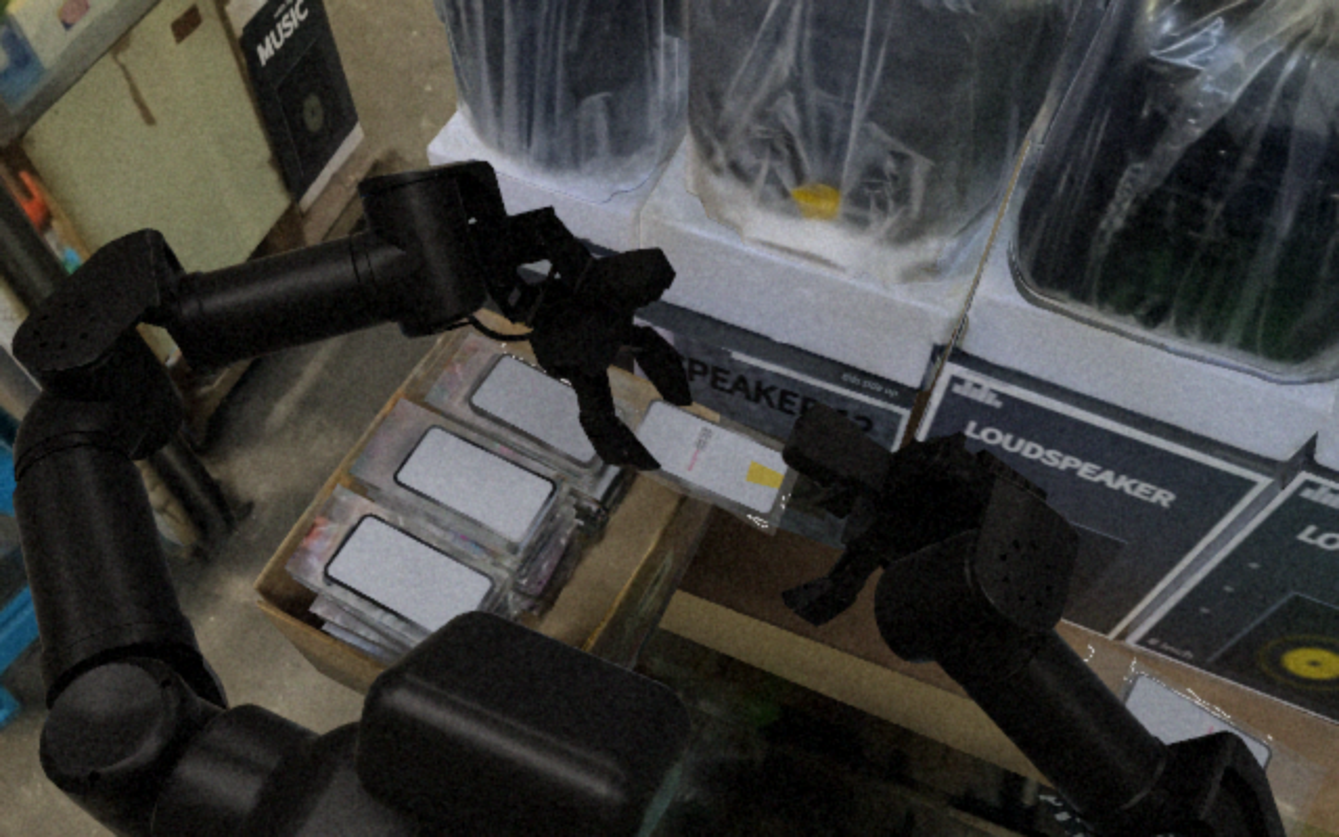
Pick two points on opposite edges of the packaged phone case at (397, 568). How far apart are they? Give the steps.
True size ~ 9.9 cm
Edges: (372, 617), (419, 527)
Size in the image = sqrt((419 - 372)**2 + (617 - 527)**2) = 102 px
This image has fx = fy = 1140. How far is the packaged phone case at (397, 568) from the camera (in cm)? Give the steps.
Distance = focal length * true size / size in the image = 1140 * 9.9 / 102 = 110.6 cm
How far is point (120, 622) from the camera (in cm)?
71.1
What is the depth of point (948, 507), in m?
0.797
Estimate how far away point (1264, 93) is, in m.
0.729
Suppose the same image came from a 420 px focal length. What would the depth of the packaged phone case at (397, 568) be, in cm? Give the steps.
Distance = focal length * true size / size in the image = 420 * 9.9 / 102 = 40.8 cm
